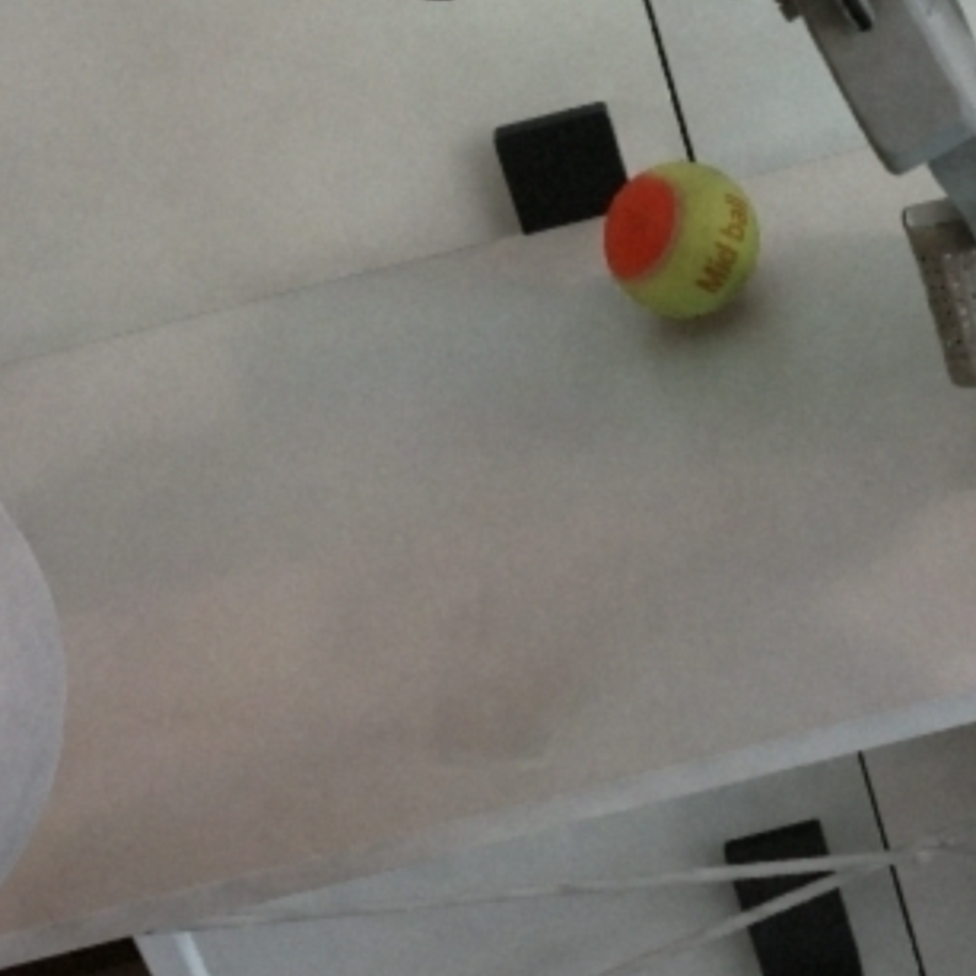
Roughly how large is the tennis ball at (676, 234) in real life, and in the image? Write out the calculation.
True span ≈ 6.5 cm
Opposite edges: (626, 184), (737, 295)
Span in the image = √((737 - 626)² + (295 - 184)²) = 157 px
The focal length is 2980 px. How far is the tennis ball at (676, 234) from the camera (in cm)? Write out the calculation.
Depth = focal length · true span / span in the image = 2980 · 6.5 / 157 = 123.4 cm
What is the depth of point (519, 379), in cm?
125.2
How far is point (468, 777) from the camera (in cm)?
104.1
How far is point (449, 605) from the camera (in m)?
1.128
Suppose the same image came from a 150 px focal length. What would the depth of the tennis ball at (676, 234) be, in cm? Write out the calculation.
Depth = focal length · true span / span in the image = 150 · 6.5 / 157 = 6.2 cm
